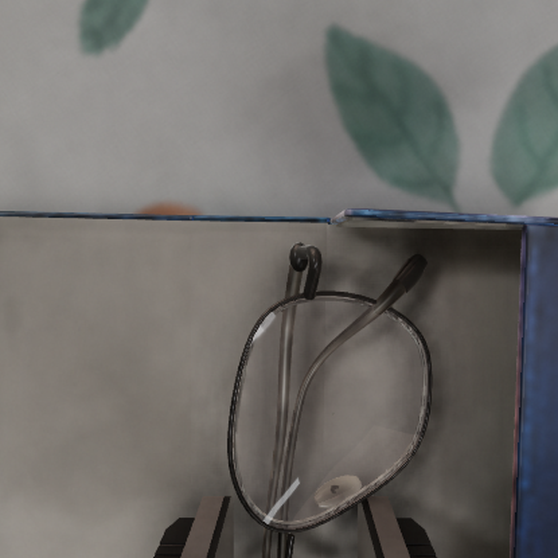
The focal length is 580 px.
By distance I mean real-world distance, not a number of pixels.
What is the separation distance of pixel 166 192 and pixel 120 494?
0.08 metres

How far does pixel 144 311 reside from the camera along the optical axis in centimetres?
14.6

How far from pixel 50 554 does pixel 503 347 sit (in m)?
0.12

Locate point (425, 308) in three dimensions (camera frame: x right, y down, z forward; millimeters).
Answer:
(36, 7, 144)

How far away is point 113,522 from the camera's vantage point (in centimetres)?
15.2

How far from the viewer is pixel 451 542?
0.494ft

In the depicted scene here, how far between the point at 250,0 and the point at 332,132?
0.124 feet

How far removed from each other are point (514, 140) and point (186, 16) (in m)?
0.09

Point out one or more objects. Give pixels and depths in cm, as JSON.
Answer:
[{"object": "eyeglasses", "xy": [309, 335], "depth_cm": 12.6}]

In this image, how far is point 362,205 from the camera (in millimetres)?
145

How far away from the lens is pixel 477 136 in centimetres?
14.2

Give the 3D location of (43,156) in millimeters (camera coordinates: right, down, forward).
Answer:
(-58, -30, 144)

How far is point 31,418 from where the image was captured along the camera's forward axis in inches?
5.88

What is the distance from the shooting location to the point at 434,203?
0.14 meters

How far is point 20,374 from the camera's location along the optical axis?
0.15 m
